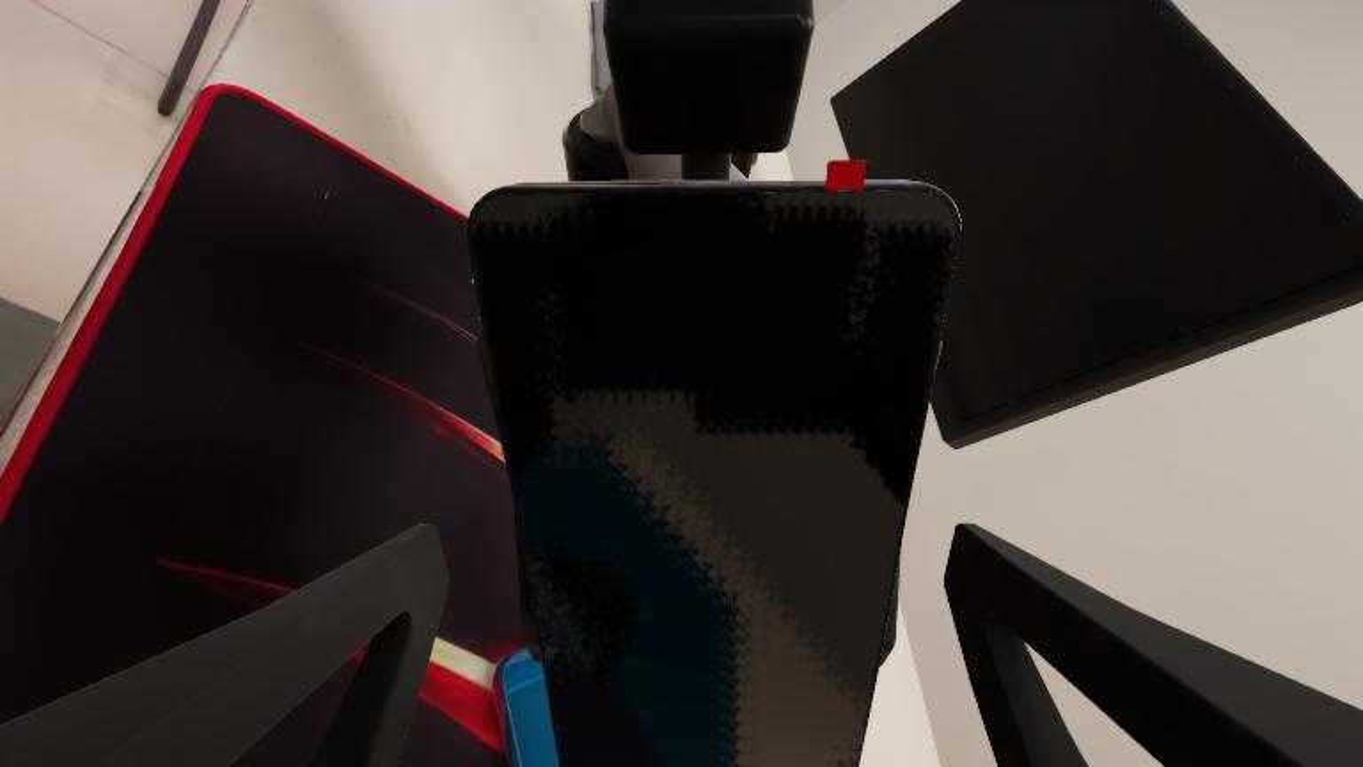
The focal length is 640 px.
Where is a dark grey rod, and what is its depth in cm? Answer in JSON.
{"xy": [165, 100], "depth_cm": 103.3}
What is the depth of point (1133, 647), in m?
0.067
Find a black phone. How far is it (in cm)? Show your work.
Pixel: (641, 412)
Opposite edges: (511, 488), (917, 457)
Size in the image = sqrt((917 - 511)^2 + (488 - 457)^2) = 407 px
Actual size ≈ 7.4 cm
Distance = focal length * actual size / size in the image = 640 * 7.4 / 407 = 11.6 cm
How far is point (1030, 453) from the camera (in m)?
1.795
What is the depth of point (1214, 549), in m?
1.453
